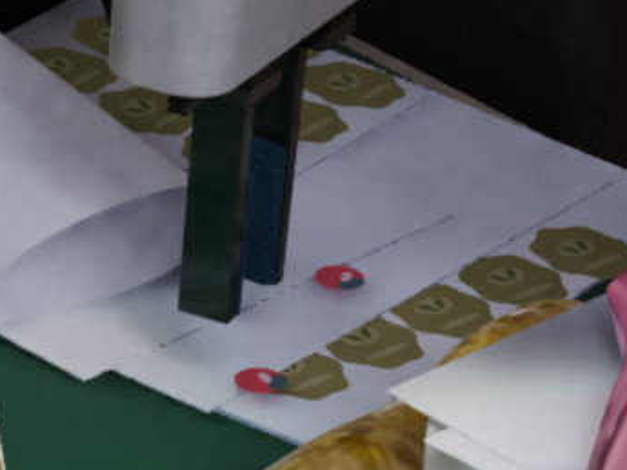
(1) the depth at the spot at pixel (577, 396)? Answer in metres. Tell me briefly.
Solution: 2.08 m or so.
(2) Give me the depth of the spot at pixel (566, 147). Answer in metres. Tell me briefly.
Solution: 2.45 m, roughly.
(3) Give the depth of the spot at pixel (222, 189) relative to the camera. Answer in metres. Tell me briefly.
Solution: Roughly 2.19 m.
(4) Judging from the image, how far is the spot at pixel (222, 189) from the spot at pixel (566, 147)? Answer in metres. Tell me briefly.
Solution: Roughly 0.29 m in a straight line.
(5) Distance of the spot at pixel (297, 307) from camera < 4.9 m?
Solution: Yes
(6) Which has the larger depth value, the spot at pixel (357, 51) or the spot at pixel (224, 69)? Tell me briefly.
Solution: That's the spot at pixel (357, 51).
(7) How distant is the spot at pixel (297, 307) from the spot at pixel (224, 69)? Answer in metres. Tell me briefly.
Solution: ~0.22 m
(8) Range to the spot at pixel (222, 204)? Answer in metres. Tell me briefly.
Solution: It's 2.19 m away.
